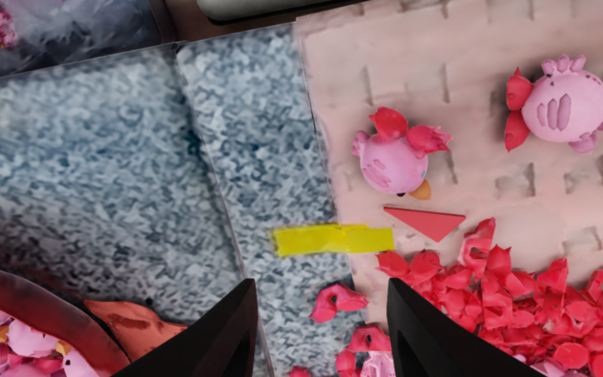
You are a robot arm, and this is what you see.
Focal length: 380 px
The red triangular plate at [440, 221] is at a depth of 19.3 centimeters.
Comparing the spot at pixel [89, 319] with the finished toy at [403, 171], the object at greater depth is the spot at pixel [89, 319].
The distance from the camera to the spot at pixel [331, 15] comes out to 16.0 centimeters.
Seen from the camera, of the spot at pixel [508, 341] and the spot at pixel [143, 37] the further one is the spot at pixel [143, 37].
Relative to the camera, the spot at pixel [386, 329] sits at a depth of 22.8 centimeters.
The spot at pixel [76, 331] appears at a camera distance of 19.5 centimeters.
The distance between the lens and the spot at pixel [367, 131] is 17.8 centimeters.
